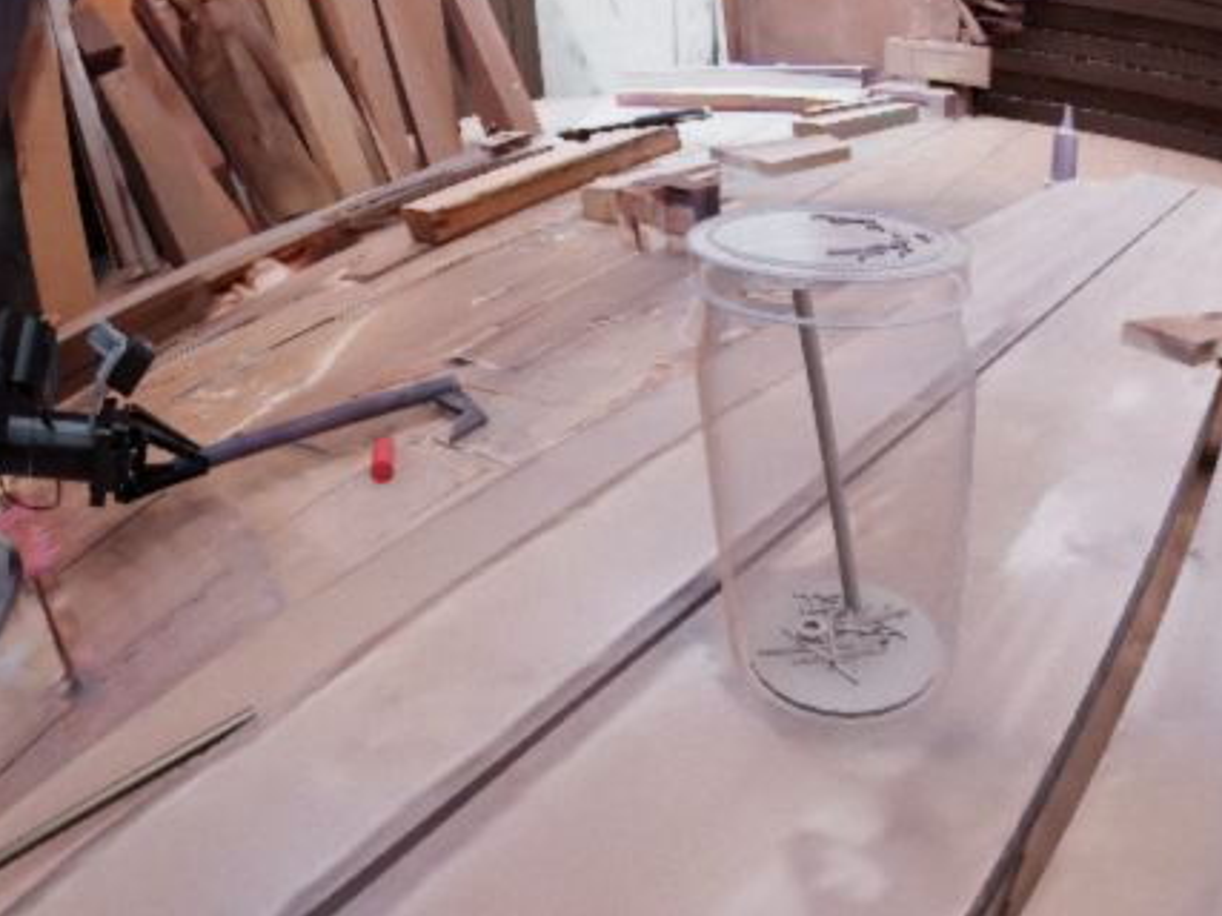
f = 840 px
Please check if the clear cylindrical container's width goes beyond 60 mm. Yes or no? Yes
what length is the clear cylindrical container Somewhere around 168 mm.
